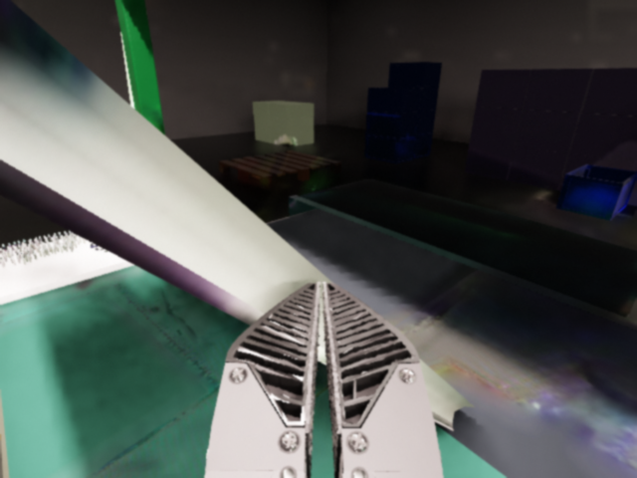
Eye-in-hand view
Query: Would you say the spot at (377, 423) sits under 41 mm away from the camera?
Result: no
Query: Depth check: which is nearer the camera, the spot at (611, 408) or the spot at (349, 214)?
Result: the spot at (611, 408)
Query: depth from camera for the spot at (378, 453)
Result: 85 mm
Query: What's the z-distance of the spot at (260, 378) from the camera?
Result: 102 mm
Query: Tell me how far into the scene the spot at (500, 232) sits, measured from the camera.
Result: 917 mm
